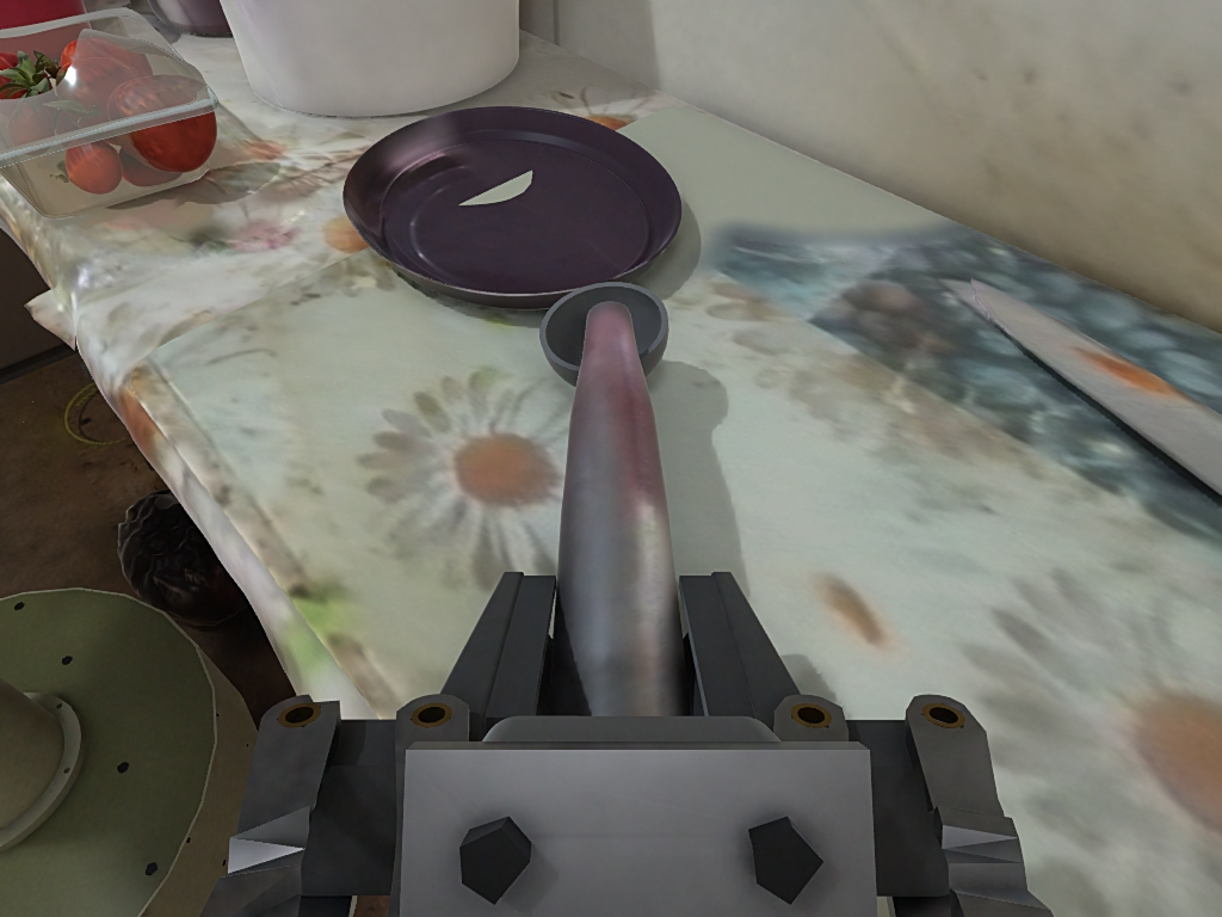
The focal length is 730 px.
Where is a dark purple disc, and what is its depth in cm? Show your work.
Location: (602, 186)
Edge pixels: (345, 208), (682, 208)
Size in pixels = 682 - 345 = 337 px
Real size: about 15.1 cm
Distance = focal length * real size / size in pixels = 730 * 15.1 / 337 = 32.7 cm
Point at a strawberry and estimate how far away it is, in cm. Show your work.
Location: (185, 139)
Edge pixels: (172, 121), (184, 173)
Size in pixels = sqrt((184 - 172)^2 + (173 - 121)^2) = 53 px
Real size: about 2.4 cm
Distance = focal length * real size / size in pixels = 730 * 2.4 / 53 = 33.1 cm
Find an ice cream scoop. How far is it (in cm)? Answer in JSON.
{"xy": [605, 639], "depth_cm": 14.8}
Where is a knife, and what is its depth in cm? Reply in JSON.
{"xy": [1098, 364], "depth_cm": 26.7}
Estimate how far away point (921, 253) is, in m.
0.322
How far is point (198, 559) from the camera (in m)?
1.265
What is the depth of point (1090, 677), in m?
0.191
